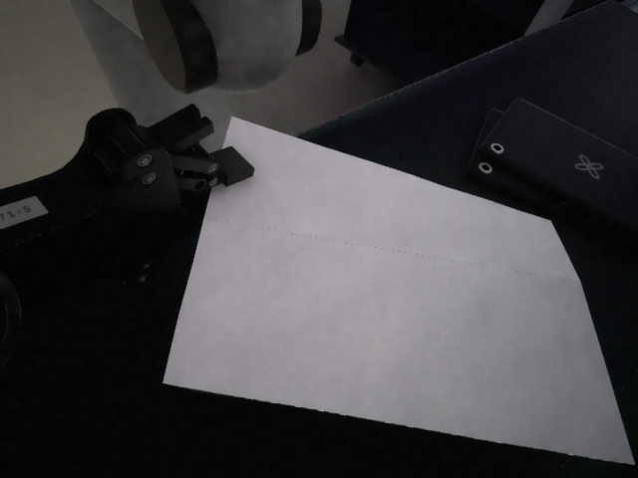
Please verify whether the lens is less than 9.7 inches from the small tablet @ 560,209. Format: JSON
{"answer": false}
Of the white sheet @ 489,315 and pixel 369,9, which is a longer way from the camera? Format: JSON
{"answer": "pixel 369,9"}
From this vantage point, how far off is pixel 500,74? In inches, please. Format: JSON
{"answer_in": 20.8}
